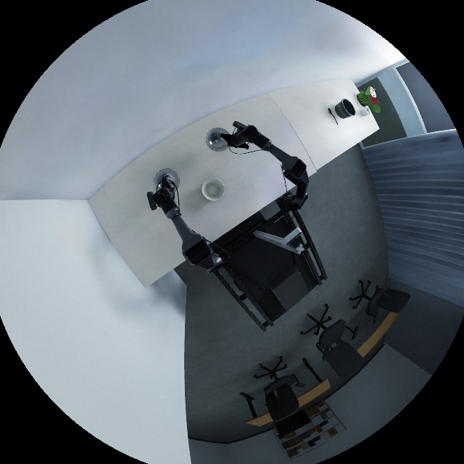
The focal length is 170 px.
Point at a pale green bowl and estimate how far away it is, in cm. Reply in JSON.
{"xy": [215, 189], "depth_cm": 98.1}
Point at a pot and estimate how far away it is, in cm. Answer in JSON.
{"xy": [348, 109], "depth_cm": 105.5}
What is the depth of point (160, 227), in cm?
94.6
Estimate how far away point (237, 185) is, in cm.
100.9
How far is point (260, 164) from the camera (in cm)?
102.1
